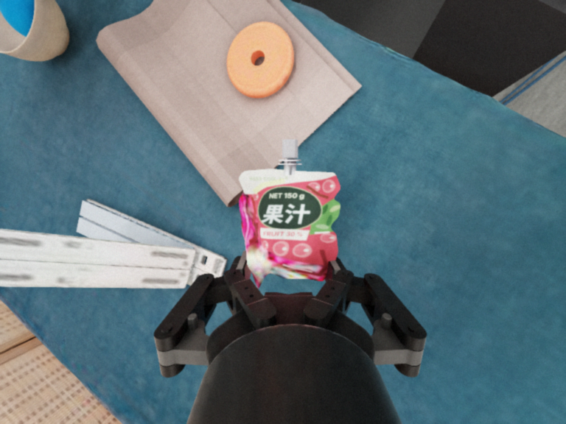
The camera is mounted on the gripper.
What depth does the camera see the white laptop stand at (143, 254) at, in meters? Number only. 0.271
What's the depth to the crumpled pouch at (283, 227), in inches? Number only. 6.7
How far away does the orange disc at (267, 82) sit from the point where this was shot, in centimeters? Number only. 26.0
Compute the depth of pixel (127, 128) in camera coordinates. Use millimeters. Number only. 332
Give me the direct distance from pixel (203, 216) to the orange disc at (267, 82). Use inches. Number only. 7.8
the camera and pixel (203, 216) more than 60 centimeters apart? Nope
